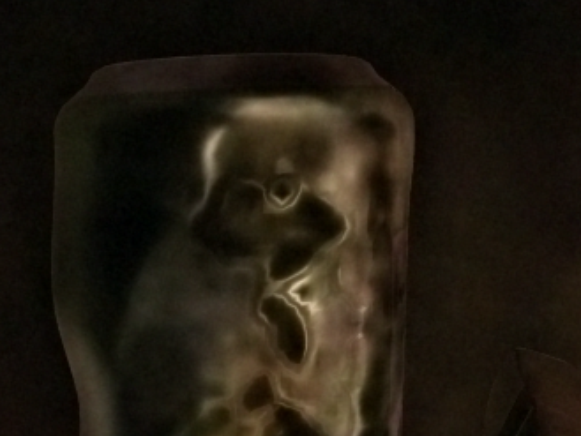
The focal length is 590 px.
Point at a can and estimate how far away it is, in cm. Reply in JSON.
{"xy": [230, 304], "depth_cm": 9.0}
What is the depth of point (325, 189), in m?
0.085
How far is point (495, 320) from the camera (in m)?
0.143
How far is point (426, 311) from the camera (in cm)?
14.6
